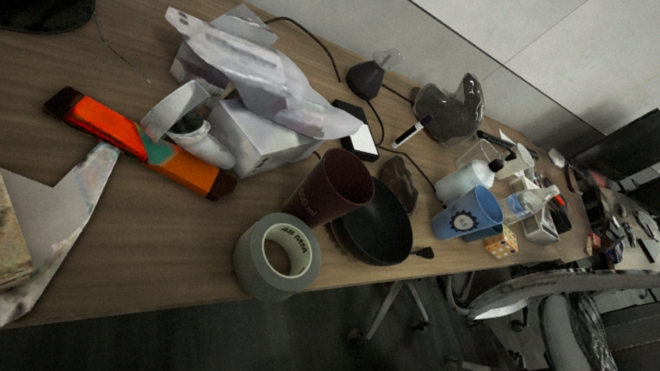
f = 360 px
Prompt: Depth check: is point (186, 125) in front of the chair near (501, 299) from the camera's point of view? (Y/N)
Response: Y

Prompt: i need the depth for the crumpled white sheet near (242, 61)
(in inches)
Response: 21.0 inches

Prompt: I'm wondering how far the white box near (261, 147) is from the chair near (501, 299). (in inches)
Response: 31.8 inches

